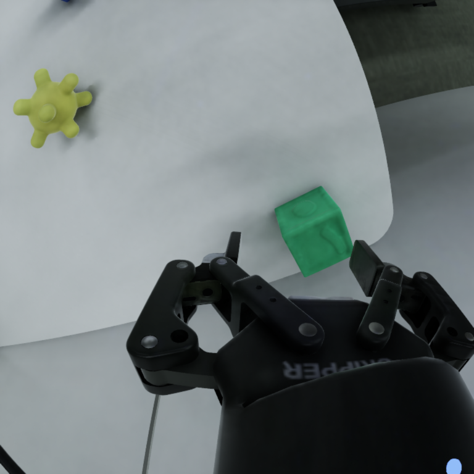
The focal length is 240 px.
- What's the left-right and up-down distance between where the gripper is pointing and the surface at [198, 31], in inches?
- Left by 3.1 in / up by 6.6 in.
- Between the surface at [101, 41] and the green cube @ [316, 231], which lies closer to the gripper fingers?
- The green cube @ [316, 231].
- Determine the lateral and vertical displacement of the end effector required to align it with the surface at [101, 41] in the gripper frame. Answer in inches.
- Left by 6.8 in / up by 6.9 in.
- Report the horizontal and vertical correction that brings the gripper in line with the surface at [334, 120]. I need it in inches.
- Right by 1.6 in / up by 3.5 in.
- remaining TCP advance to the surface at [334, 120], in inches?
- Approximately 2.9 in.
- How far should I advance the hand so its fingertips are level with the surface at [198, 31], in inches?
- Approximately 2.2 in.
